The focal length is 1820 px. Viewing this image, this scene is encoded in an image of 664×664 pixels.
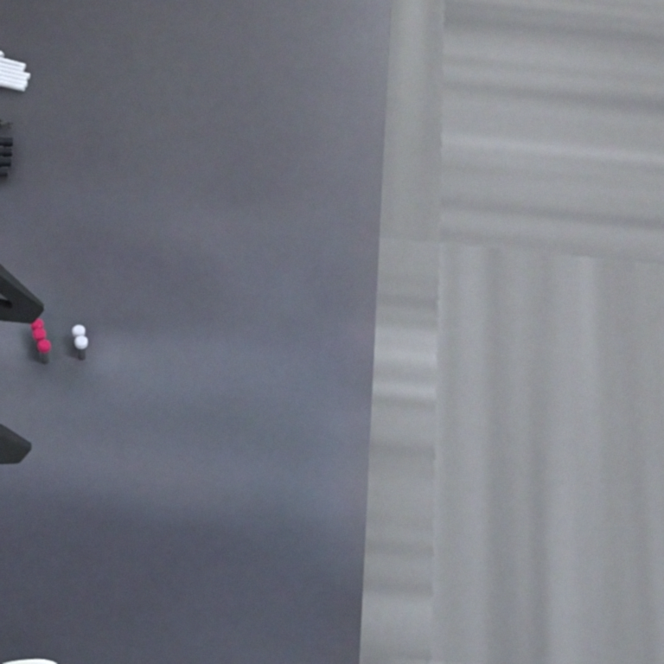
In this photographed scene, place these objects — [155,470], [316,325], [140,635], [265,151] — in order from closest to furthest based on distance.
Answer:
[140,635] → [155,470] → [316,325] → [265,151]

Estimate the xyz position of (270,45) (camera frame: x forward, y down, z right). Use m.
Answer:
(1.220, -0.192, -0.041)

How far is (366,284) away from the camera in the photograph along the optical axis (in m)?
1.096

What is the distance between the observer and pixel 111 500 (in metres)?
0.986

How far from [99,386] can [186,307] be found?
0.251 feet

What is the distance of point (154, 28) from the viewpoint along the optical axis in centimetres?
122.1

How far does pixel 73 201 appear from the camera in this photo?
1.118 m

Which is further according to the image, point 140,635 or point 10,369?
point 10,369

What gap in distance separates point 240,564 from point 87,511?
8.8 centimetres

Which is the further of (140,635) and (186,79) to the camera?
(186,79)

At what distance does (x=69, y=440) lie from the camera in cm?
100.8

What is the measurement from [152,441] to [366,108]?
29.9 centimetres

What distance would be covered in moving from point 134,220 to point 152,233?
1.5 centimetres

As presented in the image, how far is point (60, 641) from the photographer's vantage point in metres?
0.930

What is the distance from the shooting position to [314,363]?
3.464 feet

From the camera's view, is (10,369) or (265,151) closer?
(10,369)

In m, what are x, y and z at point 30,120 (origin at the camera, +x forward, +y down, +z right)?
(1.158, -0.134, -0.191)

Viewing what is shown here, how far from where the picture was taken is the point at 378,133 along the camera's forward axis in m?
1.177

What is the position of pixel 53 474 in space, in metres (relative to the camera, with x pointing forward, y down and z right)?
(0.993, 0.078, -0.152)

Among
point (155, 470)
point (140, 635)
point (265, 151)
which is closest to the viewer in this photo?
point (140, 635)

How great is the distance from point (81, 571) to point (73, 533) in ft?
0.081

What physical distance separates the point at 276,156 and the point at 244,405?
0.198m

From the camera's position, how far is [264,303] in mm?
1080
